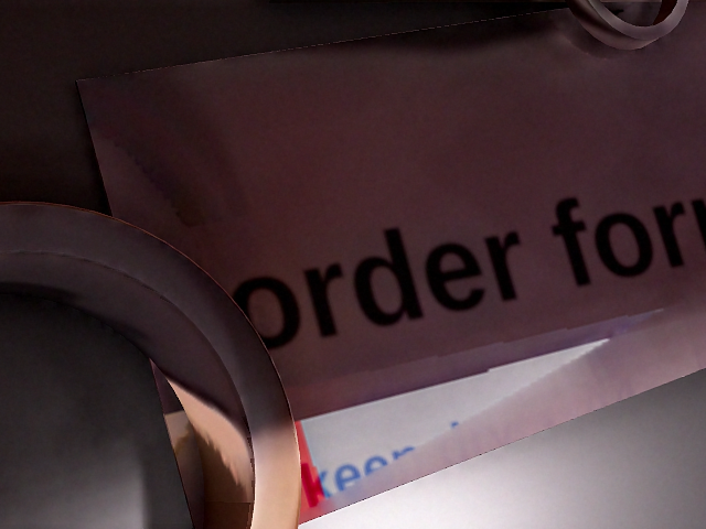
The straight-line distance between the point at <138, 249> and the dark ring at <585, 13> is 125mm.
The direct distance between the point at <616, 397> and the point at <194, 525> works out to 99mm.
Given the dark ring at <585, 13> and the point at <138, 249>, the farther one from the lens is the dark ring at <585, 13>.
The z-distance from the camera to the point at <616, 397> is 349mm.
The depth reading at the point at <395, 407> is 329mm.
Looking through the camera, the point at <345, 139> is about 342mm away.
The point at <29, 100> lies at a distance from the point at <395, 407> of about 95mm.
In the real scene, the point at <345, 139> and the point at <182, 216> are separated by 41mm, point to point.
